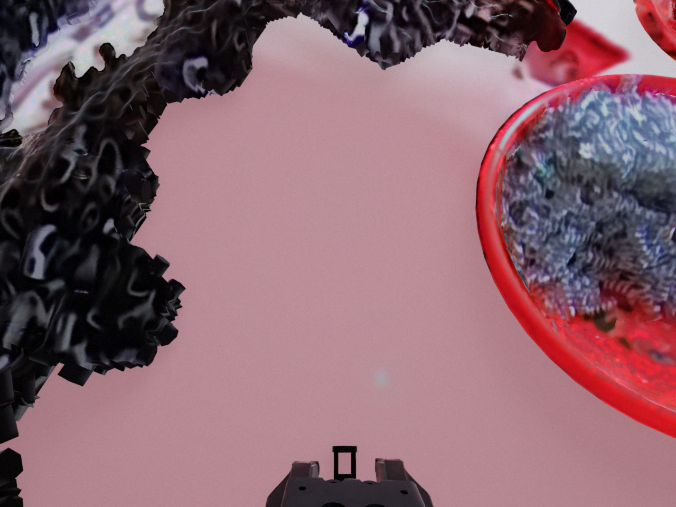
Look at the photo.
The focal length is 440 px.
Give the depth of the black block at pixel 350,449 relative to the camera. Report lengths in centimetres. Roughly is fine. Approximately 20 centimetres
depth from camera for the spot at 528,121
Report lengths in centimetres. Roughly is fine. Approximately 27 centimetres
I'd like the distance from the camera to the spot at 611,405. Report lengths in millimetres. Approximately 200 millimetres
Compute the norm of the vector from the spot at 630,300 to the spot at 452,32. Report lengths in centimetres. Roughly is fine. Approximately 23 centimetres
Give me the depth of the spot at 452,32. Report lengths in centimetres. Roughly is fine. Approximately 33 centimetres
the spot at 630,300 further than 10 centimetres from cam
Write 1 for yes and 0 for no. 1
